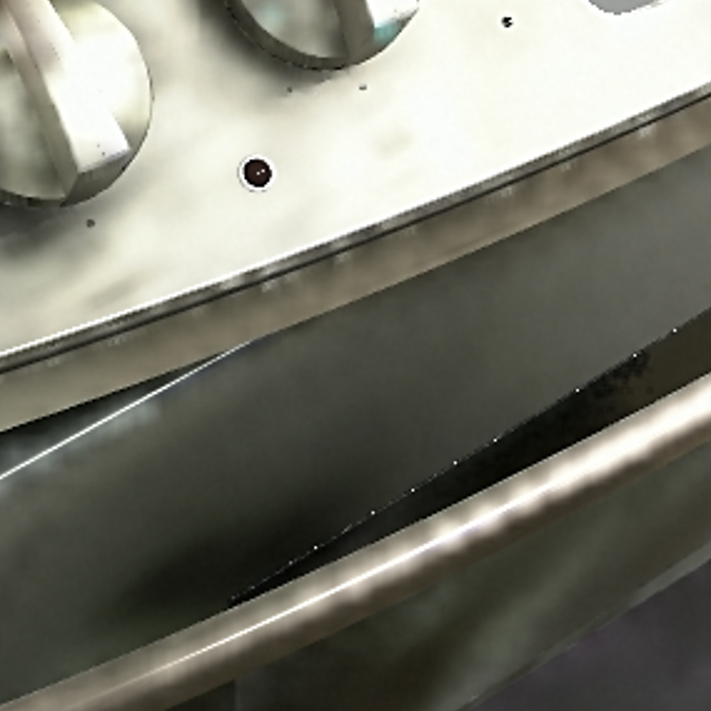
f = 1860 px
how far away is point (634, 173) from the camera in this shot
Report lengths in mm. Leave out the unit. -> 534
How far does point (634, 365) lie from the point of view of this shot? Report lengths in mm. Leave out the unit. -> 708
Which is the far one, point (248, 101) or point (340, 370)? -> point (340, 370)
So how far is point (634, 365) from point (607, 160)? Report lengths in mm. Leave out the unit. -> 210
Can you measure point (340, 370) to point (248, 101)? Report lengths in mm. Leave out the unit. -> 122
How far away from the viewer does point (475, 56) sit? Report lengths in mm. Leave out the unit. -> 481
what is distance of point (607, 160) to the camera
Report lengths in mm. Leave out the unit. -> 510
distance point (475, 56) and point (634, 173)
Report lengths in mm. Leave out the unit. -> 77
